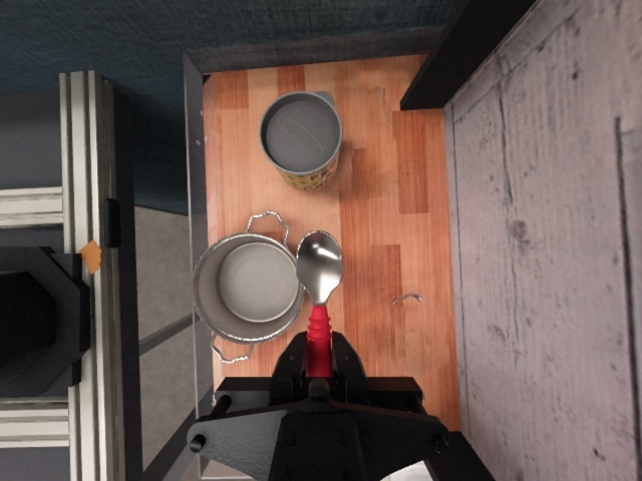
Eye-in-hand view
Q: Tell me the distance between the camera and the spoon near <318, 252>.
A) 14.6 cm B) 9.0 cm C) 23.7 cm D) 5.6 cm
A: A)
Q: How big is the depth gap between the silver pan near <257, 300> and the can near <296, 142>?
A) 5.3 cm B) 0.8 cm C) 2.8 cm D) 1.4 cm
A: A)
Q: depth check: the spot at pixel <86, 407> vs the spot at pixel <625, 172>, which is farther
A) the spot at pixel <86, 407> B) the spot at pixel <625, 172>
A: A)
Q: What depth does the camera see the spot at pixel <460, 337> at?
A) 20.7 cm B) 40.2 cm
A: A)
Q: The spot at pixel <184, 441> vs the spot at pixel <599, 7>: is the first one nearer the camera?
A) No B) Yes
A: A)
Q: I want to know how far the spot at pixel <391, 413> is from the camera.
A) 7.9 cm B) 4.8 cm
A: A)
Q: Say how far the can near <296, 142> is from the spoon near <318, 252>.
A) 9.6 cm B) 14.3 cm
A: A)
